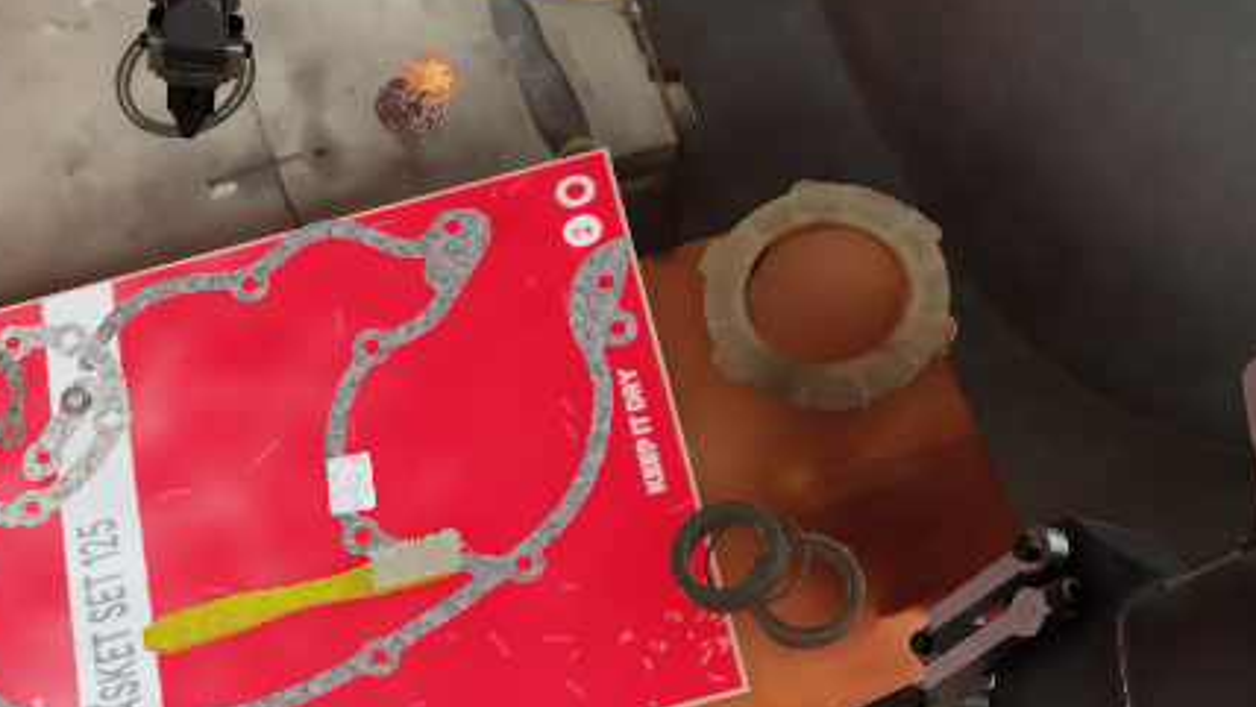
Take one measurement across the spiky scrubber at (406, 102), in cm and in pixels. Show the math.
Actual size ≈ 4.2 cm
Edges: (384, 125), (448, 61)
Apparent size = sqrt((448 - 384)^2 + (125 - 61)^2) = 91 px
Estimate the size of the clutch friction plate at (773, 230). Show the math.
Actual size ≈ 9.1 cm
Edges: (707, 317), (947, 279)
Apparent size = sqrt((947 - 707)^2 + (317 - 279)^2) = 243 px
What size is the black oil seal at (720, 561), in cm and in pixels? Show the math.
Actual size ≈ 4.0 cm
Edges: (677, 583), (780, 532)
Apparent size = sqrt((780 - 677)^2 + (583 - 532)^2) = 115 px
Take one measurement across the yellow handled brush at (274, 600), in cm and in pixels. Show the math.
Actual size ≈ 11.9 cm
Edges: (144, 638), (460, 548)
Apparent size = sqrt((460 - 144)^2 + (638 - 548)^2) = 329 px
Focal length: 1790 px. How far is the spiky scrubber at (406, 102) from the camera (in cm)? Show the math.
Depth = focal length * actual size / apparent size = 1790 * 4.2 / 91 = 82.6 cm
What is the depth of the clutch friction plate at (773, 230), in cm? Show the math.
Depth = focal length * actual size / apparent size = 1790 * 9.1 / 243 = 67.0 cm
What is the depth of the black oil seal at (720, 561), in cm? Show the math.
Depth = focal length * actual size / apparent size = 1790 * 4.0 / 115 = 62.3 cm
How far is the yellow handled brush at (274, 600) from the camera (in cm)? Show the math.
Depth = focal length * actual size / apparent size = 1790 * 11.9 / 329 = 64.7 cm
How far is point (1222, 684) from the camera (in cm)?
32.0
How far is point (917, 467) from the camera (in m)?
0.649
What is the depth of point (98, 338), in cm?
69.6
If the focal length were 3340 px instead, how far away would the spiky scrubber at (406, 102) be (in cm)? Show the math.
Depth = focal length * actual size / apparent size = 3340 * 4.2 / 91 = 154.2 cm
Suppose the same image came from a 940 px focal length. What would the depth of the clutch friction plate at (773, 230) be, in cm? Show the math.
Depth = focal length * actual size / apparent size = 940 * 9.1 / 243 = 35.2 cm
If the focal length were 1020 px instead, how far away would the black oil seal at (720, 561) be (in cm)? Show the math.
Depth = focal length * actual size / apparent size = 1020 * 4.0 / 115 = 35.5 cm
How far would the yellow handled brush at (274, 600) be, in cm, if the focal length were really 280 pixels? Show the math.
Depth = focal length * actual size / apparent size = 280 * 11.9 / 329 = 10.1 cm
